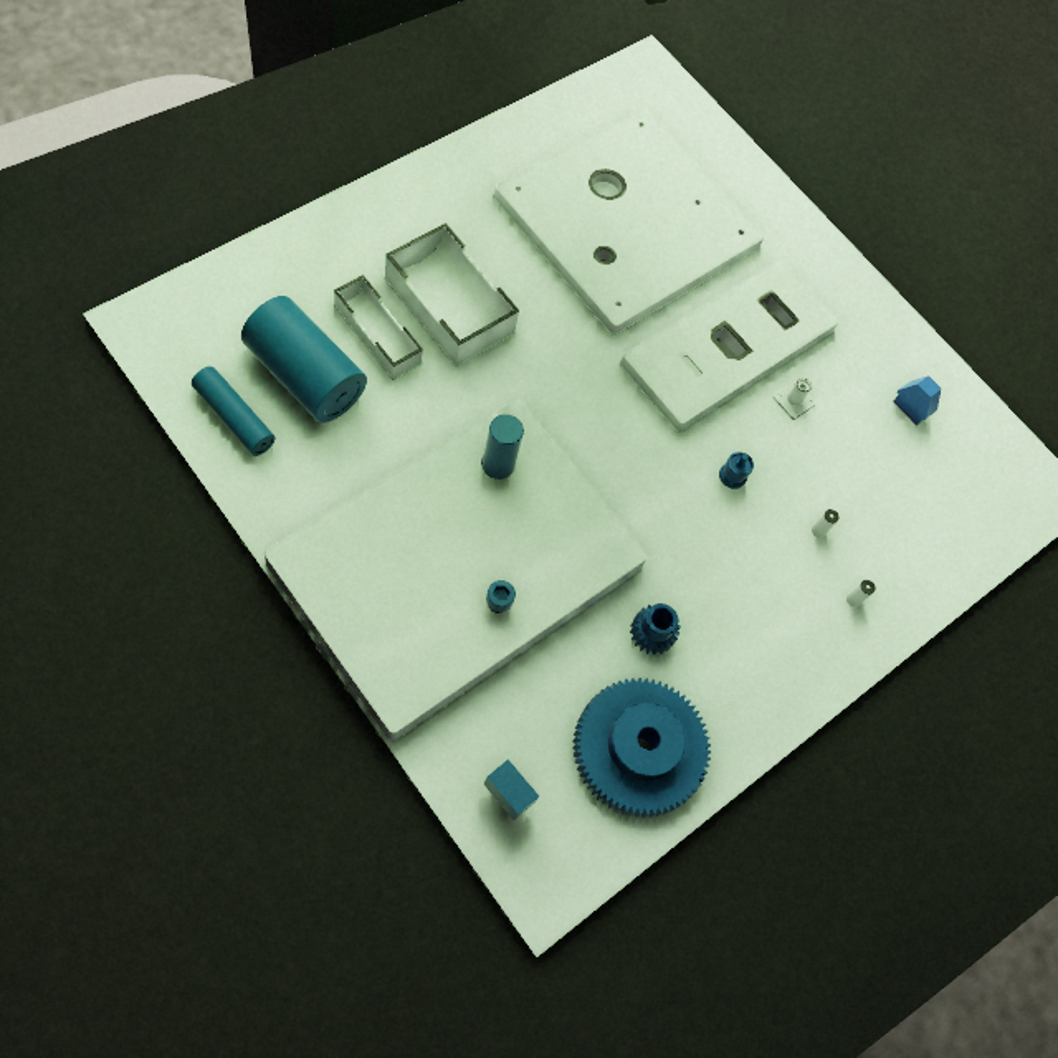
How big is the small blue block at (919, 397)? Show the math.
Physical size: about 2.2 cm
Edge pixels: (906, 384), (934, 413)
Apparent size = sqrt((934 - 906)^2 + (413 - 384)^2) = 40 px
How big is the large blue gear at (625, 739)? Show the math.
Physical size: about 6.2 cm
Edge pixels: (580, 717), (704, 779)
Apparent size = sqrt((704 - 580)^2 + (779 - 717)^2) = 139 px
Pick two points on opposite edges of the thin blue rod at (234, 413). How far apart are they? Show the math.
Physical size: about 5.2 cm
Edge pixels: (198, 371), (267, 450)
Apparent size = sqrt((267 - 198)^2 + (450 - 371)^2) = 105 px
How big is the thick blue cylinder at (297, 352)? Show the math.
Physical size: about 6.6 cm
Edge pixels: (256, 309), (350, 407)
Apparent size = sqrt((350 - 256)^2 + (407 - 309)^2) = 136 px
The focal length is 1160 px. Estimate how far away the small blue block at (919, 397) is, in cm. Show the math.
Depth = focal length * physical size / apparent size = 1160 * 2.2 / 40 = 63.8 cm
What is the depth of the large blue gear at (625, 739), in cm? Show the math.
Depth = focal length * physical size / apparent size = 1160 * 6.2 / 139 = 51.7 cm
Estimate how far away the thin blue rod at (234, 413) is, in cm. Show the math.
Depth = focal length * physical size / apparent size = 1160 * 5.2 / 105 = 57.4 cm
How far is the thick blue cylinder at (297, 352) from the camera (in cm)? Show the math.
Depth = focal length * physical size / apparent size = 1160 * 6.6 / 136 = 56.3 cm
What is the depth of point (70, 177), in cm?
62.7
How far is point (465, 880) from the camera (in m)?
0.51
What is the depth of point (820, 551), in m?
0.59
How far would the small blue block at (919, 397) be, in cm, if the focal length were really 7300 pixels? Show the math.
Depth = focal length * physical size / apparent size = 7300 * 2.2 / 40 = 401.5 cm
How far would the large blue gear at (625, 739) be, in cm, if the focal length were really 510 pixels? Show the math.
Depth = focal length * physical size / apparent size = 510 * 6.2 / 139 = 22.7 cm
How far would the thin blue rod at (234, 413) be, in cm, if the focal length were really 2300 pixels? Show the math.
Depth = focal length * physical size / apparent size = 2300 * 5.2 / 105 = 113.9 cm
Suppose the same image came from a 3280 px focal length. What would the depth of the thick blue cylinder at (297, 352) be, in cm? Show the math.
Depth = focal length * physical size / apparent size = 3280 * 6.6 / 136 = 159.2 cm
